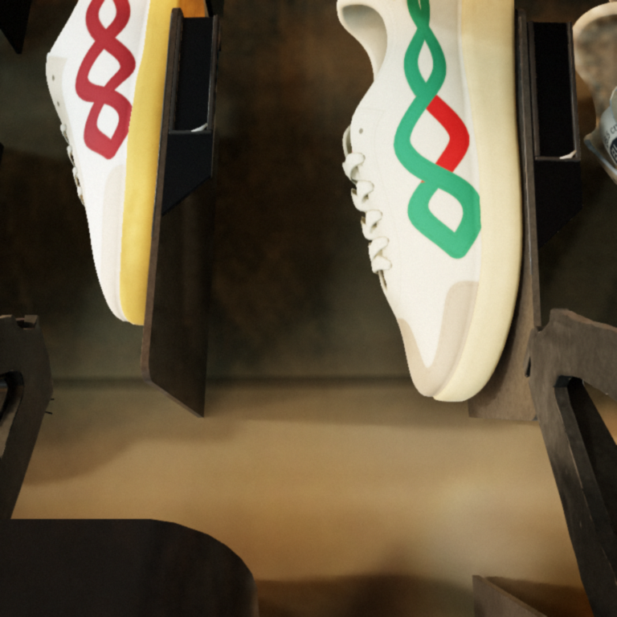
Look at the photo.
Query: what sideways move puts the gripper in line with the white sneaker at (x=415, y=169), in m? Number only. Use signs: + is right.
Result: 0.059
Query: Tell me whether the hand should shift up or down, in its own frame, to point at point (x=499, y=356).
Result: down
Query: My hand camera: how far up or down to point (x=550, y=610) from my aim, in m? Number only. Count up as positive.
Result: -0.260
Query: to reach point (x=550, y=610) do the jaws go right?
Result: yes
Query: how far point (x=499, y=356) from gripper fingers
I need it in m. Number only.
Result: 0.224
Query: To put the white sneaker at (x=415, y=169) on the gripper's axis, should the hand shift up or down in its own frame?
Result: down
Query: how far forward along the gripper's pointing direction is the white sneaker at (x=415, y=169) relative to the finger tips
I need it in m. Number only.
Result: 0.212
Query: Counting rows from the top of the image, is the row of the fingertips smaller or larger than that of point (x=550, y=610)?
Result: smaller
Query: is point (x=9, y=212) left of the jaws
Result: yes
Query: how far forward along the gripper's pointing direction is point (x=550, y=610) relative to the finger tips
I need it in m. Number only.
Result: 0.133
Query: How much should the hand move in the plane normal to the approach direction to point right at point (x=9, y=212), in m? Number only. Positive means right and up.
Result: -0.217, -0.082
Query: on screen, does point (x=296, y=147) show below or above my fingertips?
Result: above
